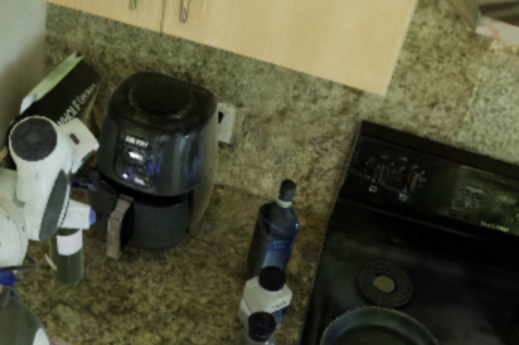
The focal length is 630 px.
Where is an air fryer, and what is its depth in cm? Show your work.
Pixel: (160, 205)
Opposite edges: (129, 246), (180, 79)
Apparent span = sqrt((180 - 129)**2 + (246 - 79)**2) = 175 px
Actual span ~ 40.1 cm
Depth = focal length * actual span / apparent span = 630 * 40.1 / 175 = 144.4 cm
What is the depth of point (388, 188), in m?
1.44
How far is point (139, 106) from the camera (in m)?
1.33
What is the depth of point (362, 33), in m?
1.02
